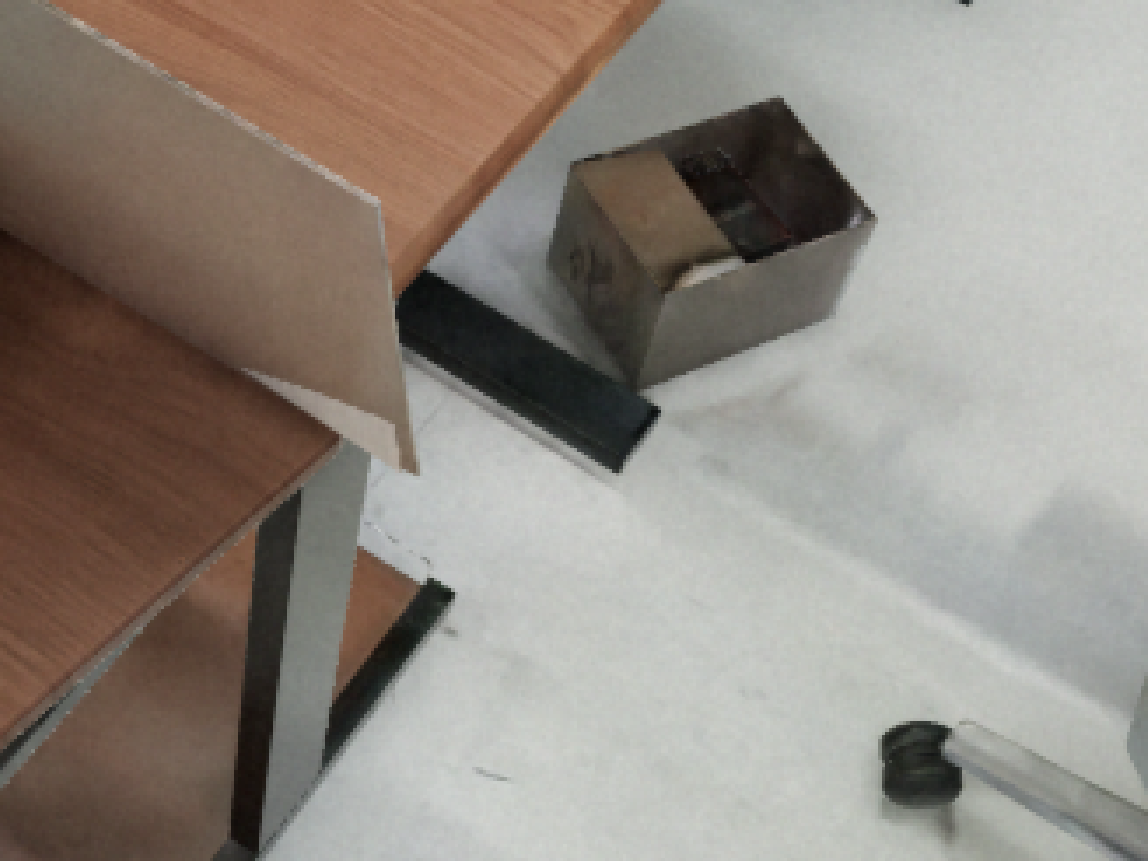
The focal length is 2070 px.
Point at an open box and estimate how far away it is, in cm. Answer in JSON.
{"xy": [663, 313], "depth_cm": 176.3}
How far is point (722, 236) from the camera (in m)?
1.817
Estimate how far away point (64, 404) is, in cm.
101.7
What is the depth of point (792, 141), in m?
1.918
